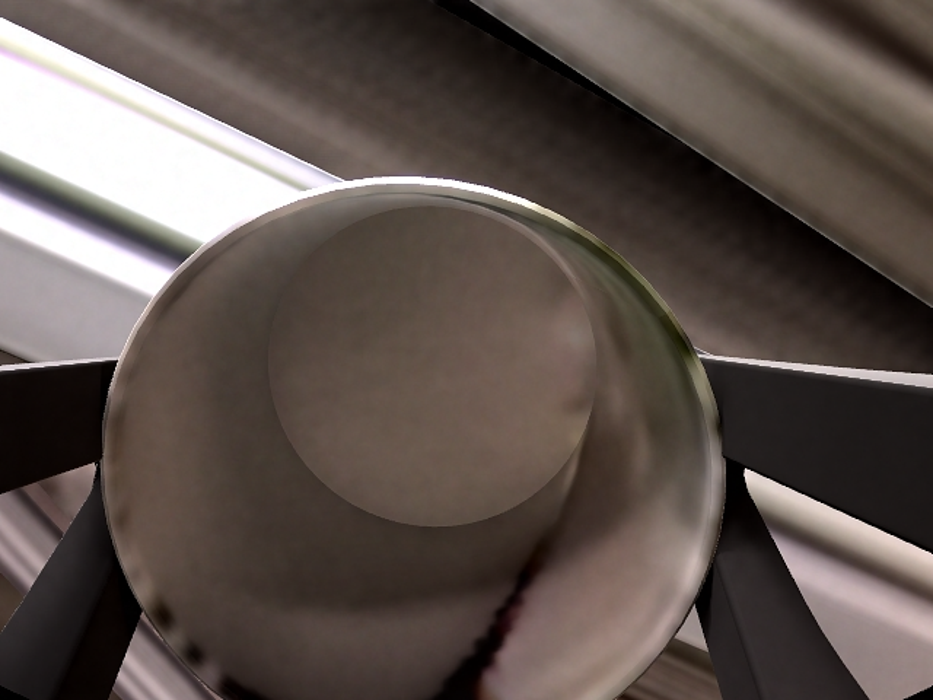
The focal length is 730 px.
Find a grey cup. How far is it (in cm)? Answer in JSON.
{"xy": [267, 411], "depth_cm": 12.0}
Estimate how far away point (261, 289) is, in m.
0.105
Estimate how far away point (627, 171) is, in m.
0.202
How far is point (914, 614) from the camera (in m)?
0.206
